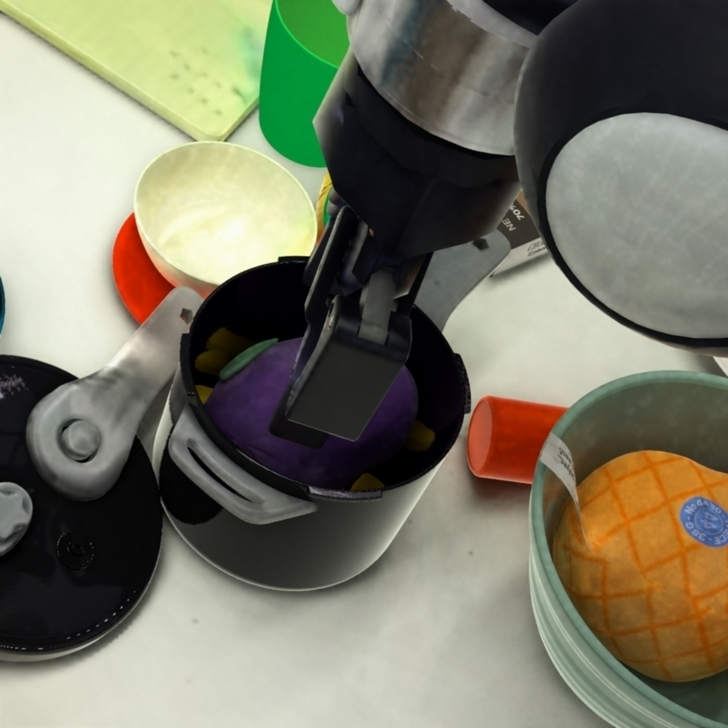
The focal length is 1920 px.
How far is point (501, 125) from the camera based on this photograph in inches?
22.81

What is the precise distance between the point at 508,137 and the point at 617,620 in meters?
0.25

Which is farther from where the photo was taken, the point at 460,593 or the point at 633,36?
the point at 460,593

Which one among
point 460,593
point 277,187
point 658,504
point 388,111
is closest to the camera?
point 388,111

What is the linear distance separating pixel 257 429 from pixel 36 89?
239 millimetres

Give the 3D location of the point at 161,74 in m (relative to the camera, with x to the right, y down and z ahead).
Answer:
(-0.097, -0.139, 0.920)

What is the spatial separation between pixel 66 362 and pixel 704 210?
435mm

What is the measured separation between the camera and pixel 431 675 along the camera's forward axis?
782mm

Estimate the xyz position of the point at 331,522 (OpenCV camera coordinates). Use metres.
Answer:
(-0.012, 0.060, 0.732)

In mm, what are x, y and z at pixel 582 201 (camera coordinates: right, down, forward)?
(51, -38, 452)

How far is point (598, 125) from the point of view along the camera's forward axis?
44.2 cm

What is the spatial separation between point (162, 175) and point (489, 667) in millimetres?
260

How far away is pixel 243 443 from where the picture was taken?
761 mm

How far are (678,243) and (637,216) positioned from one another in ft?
0.04

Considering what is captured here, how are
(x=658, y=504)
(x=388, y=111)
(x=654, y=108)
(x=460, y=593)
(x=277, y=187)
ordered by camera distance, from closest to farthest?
(x=654, y=108)
(x=388, y=111)
(x=658, y=504)
(x=460, y=593)
(x=277, y=187)

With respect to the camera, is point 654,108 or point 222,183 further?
point 222,183

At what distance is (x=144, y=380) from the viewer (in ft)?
2.56

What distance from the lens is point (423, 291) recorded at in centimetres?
79.9

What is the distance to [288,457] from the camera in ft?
2.48

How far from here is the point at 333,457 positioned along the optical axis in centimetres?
75.8

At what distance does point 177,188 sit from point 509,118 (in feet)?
1.03

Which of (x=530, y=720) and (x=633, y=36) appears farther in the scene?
(x=530, y=720)

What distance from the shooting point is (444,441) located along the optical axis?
767 mm
